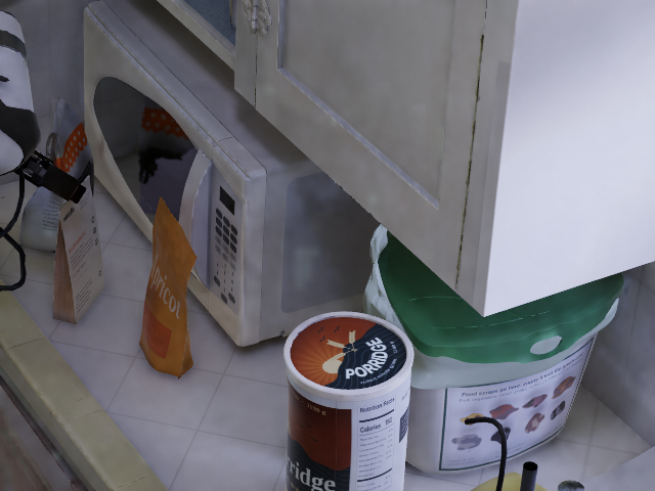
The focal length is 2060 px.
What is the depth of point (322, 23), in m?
2.090
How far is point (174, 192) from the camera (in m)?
2.485
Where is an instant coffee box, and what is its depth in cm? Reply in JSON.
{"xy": [85, 261], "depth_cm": 246.8}
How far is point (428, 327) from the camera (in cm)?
214.2
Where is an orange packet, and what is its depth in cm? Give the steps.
Pixel: (168, 266)
Opposite edges: (165, 373), (171, 213)
Apparent size = sqrt((171 - 165)**2 + (373 - 213)**2) = 160 px
True size ~ 19.0 cm
Depth = focal length * true size / apparent size = 2060 * 19.0 / 160 = 244.6 cm
